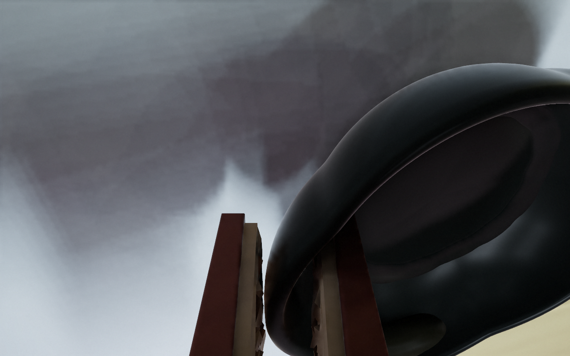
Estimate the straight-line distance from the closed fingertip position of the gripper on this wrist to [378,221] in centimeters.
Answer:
2.0

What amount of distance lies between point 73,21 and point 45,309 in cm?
6.7

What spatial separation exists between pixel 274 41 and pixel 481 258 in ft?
0.205

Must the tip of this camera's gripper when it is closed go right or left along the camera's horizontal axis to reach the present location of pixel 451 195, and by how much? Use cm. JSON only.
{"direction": "right", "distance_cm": 3.0}

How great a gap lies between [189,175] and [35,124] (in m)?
0.029

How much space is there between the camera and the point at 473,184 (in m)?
0.106

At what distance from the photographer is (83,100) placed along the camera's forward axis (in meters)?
0.092

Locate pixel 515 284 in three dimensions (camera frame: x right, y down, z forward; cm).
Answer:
(4.7, 2.2, 12.1)

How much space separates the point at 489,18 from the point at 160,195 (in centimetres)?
7.0

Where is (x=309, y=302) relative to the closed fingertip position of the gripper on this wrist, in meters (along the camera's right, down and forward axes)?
(0.004, 0.007, 0.008)

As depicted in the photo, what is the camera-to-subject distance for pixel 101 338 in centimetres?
13.7

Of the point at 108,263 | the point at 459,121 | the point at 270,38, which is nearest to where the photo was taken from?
the point at 459,121

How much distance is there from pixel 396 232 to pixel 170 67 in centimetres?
5.0

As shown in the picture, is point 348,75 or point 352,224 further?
point 348,75

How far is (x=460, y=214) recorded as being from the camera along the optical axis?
0.367ft

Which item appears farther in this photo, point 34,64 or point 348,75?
point 348,75

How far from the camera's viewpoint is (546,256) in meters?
0.118

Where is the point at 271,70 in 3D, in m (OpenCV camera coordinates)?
(-0.002, -0.018, 0.101)

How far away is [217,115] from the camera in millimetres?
103

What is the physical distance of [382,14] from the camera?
3.96 inches

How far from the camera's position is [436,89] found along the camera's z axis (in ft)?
0.244

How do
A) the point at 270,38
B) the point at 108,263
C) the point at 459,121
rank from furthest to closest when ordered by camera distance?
the point at 108,263, the point at 270,38, the point at 459,121

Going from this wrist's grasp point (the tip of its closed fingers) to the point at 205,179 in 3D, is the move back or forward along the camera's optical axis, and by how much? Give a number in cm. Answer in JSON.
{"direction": "forward", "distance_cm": 1.7}

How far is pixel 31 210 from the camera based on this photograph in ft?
0.340

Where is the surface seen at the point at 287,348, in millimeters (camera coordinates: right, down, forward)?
(0, 27, 94)

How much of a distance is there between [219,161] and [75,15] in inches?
1.53

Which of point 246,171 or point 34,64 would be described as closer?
point 34,64
